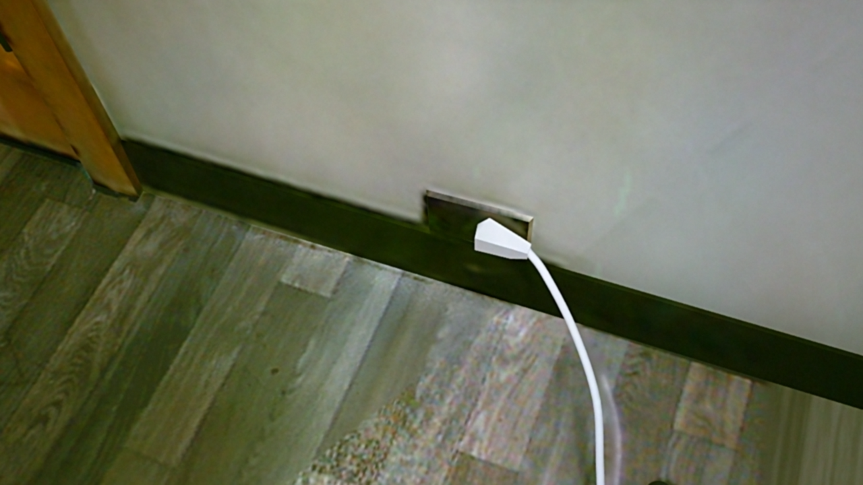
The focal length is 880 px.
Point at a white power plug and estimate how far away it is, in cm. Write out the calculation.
Pixel: (499, 237)
Endpoints: (476, 232), (530, 246)
Size in the image = sqrt((530 - 476)^2 + (246 - 232)^2) = 56 px
Physical size: about 5.6 cm
Depth = focal length * physical size / size in the image = 880 * 5.6 / 56 = 88.0 cm
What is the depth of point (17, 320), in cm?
102.0
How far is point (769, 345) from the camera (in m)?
0.892
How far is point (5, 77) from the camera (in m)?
1.015
